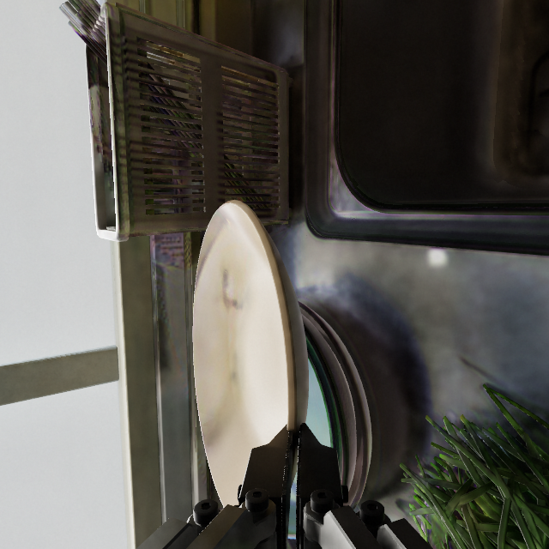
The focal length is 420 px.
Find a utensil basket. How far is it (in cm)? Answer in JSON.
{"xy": [131, 176], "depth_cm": 31.1}
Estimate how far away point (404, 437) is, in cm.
31.3
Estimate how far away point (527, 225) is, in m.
0.237
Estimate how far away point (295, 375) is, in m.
0.164
